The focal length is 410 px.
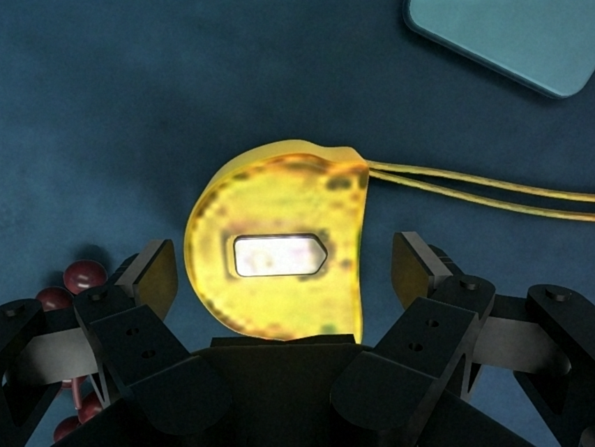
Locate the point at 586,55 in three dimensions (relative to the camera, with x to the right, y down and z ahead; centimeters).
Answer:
(10.0, -5.8, 14.7)

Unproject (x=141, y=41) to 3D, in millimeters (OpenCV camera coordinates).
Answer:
(-56, -66, 146)

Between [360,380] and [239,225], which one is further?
[239,225]

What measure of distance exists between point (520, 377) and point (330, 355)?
5.7cm

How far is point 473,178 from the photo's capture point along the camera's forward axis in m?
0.162

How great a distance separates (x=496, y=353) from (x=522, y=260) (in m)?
0.094

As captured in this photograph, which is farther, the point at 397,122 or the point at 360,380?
the point at 397,122

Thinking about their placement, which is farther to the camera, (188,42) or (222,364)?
(188,42)

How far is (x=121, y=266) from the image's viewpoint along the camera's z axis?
5.19 inches

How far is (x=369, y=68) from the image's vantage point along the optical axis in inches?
6.02

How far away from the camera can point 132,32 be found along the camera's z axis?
0.145 metres

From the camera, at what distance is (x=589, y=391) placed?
80mm

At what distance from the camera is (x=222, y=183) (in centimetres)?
13.2

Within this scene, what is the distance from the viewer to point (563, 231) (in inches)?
7.06

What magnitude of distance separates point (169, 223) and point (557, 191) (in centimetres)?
15.9

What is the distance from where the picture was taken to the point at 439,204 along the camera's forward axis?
0.173 m

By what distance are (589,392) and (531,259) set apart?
0.376ft
